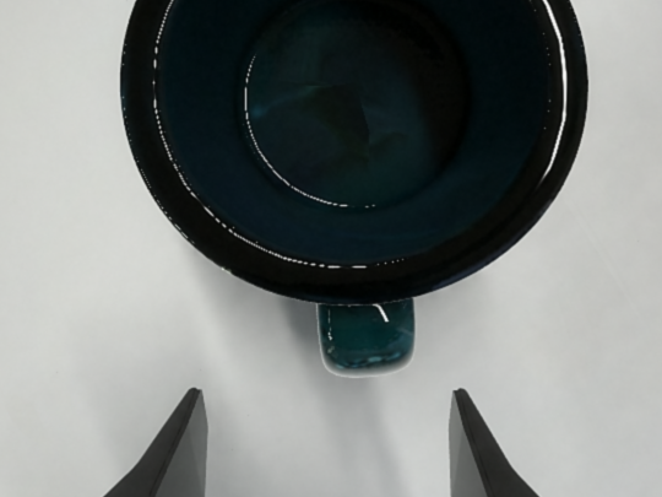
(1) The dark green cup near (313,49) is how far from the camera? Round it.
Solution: Somewhere near 18 cm.
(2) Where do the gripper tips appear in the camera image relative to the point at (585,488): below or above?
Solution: In the camera image, the gripper tips are above the point at (585,488).
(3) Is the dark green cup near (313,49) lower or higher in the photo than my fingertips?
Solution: The dark green cup near (313,49) is higher in the photo.
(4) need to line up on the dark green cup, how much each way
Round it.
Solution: Approximately 1 cm left and 8 cm up.
